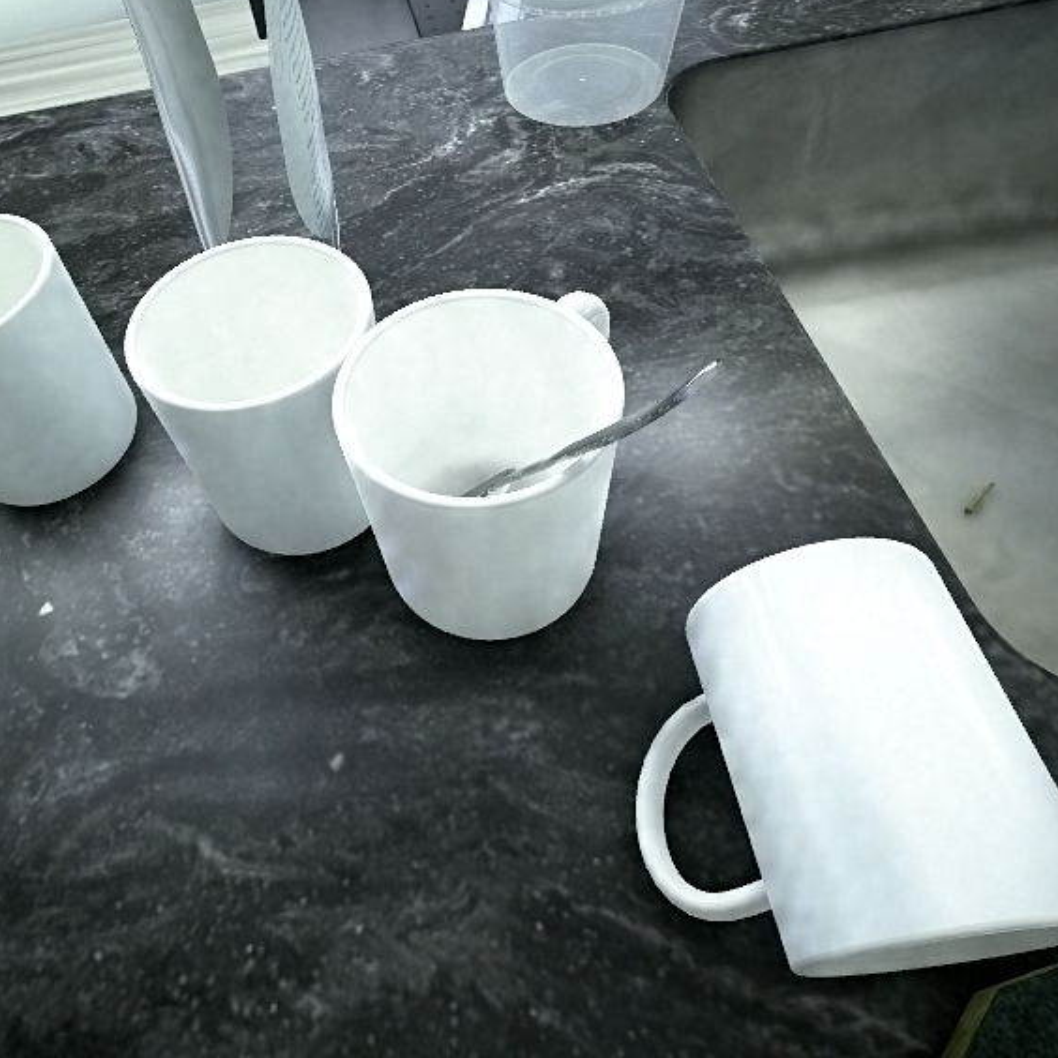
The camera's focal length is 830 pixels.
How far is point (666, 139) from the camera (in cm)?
43.5
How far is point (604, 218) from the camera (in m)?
0.402
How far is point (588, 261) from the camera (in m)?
0.385
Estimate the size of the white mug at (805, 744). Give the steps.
Physical span ≈ 10.7 cm
Edge pixels: (716, 584), (928, 965)
Apparent span = √((928 - 716)² + (965 - 584)²) = 436 px
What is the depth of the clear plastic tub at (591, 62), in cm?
41.3
